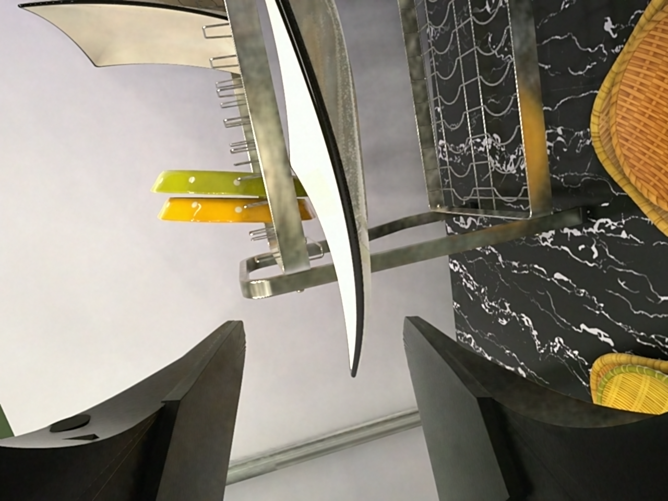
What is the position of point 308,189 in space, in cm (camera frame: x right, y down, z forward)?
(-2.1, -5.0, 35.6)

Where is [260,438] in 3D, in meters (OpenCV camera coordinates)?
(-0.162, 0.413, 0.953)

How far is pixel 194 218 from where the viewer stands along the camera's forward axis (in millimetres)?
469

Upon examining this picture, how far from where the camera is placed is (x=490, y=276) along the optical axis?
78.0 cm

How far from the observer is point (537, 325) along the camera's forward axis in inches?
26.51

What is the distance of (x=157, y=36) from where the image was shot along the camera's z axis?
1.746 feet

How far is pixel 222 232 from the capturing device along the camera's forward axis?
0.825 metres

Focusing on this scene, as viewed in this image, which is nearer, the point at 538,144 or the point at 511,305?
the point at 538,144

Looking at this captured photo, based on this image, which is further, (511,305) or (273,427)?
(273,427)

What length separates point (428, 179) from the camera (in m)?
0.767

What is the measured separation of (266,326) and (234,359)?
77.5cm

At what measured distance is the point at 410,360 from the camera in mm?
141

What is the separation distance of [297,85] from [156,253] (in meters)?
0.599

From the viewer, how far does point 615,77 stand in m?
0.418

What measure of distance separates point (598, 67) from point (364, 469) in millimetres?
813

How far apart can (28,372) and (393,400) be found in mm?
745

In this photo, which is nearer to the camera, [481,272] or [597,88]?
[597,88]
